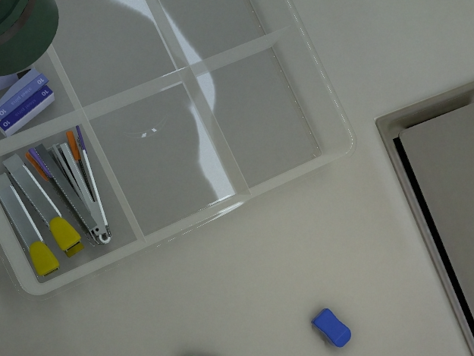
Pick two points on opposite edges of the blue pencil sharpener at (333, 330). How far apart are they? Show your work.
True size ≈ 3.6 cm
Edges: (317, 314), (346, 343)
Apparent size = √((346 - 317)² + (343 - 314)²) = 41 px
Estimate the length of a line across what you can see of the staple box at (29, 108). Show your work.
True size ≈ 5.2 cm
Edges: (1, 132), (52, 91)
Apparent size = √((52 - 1)² + (132 - 91)²) = 65 px
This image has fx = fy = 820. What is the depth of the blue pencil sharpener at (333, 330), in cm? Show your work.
Distance = focal length × true size / apparent size = 820 × 3.6 / 41 = 72.0 cm
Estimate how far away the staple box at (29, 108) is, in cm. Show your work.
Distance = focal length × true size / apparent size = 820 × 5.2 / 65 = 65.6 cm
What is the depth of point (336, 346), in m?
0.730
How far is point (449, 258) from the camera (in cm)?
78.5
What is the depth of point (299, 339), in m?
0.735
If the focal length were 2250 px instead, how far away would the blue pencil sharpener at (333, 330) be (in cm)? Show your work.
Distance = focal length × true size / apparent size = 2250 × 3.6 / 41 = 197.6 cm
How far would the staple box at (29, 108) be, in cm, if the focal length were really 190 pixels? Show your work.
Distance = focal length × true size / apparent size = 190 × 5.2 / 65 = 15.2 cm
